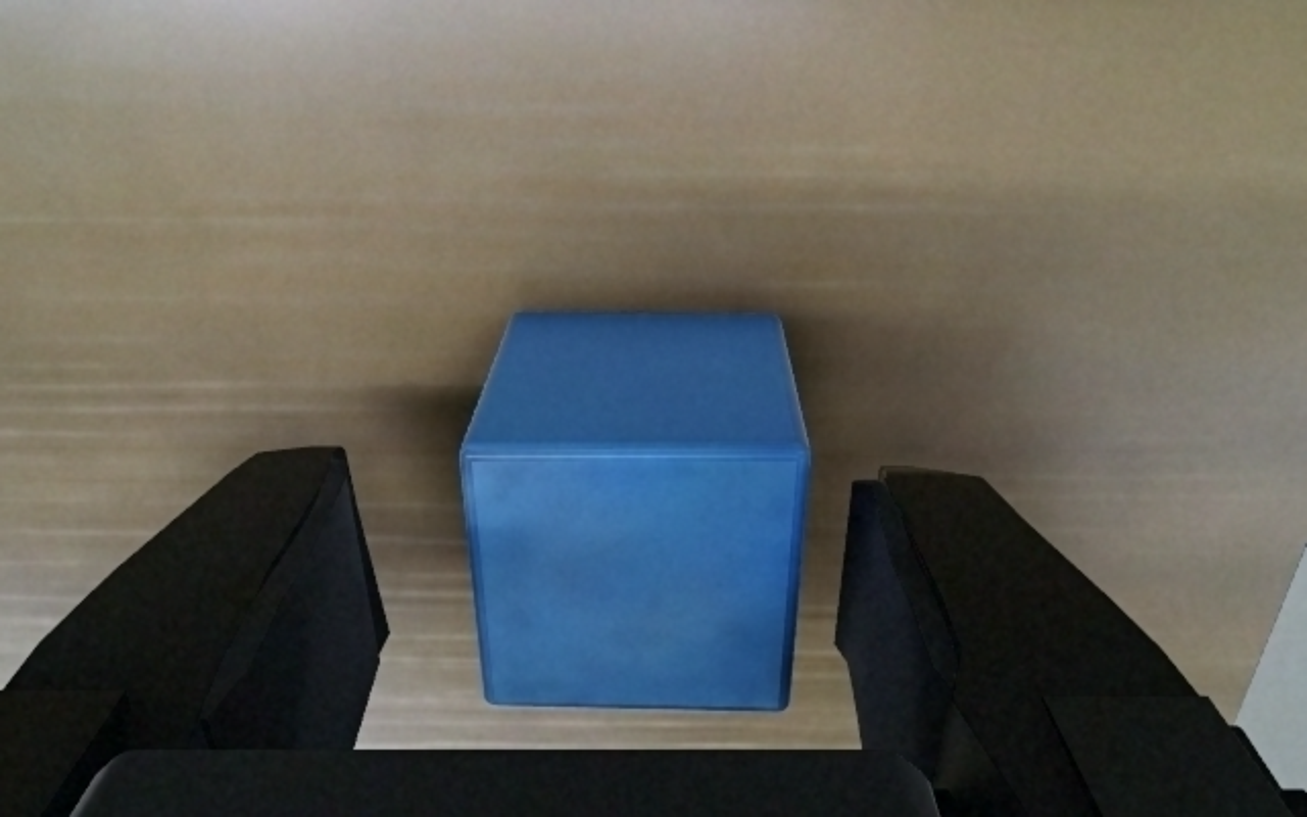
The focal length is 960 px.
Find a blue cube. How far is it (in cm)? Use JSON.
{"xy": [687, 470], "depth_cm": 7.9}
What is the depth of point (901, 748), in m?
0.078
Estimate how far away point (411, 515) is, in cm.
11.7
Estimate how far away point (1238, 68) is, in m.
0.090
